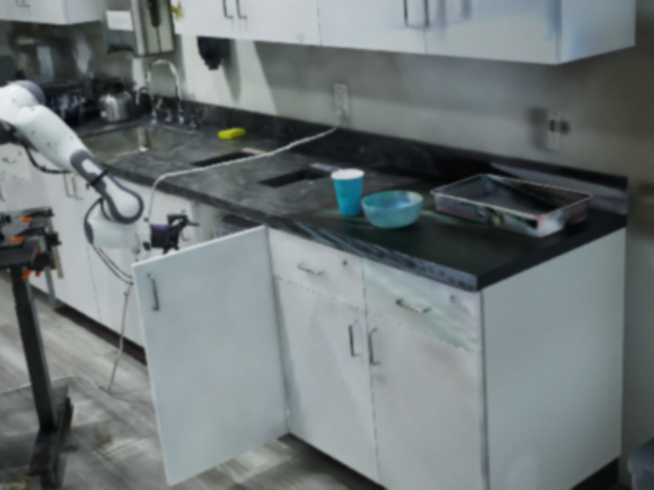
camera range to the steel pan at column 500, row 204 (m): 2.74
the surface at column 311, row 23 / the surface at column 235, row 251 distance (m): 0.74
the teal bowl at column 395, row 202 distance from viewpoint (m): 2.73
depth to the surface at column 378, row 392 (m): 2.69
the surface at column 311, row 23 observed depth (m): 2.93
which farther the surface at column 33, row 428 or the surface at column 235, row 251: surface at column 33, row 428
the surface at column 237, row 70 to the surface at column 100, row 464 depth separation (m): 0.65
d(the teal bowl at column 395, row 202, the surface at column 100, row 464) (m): 1.39
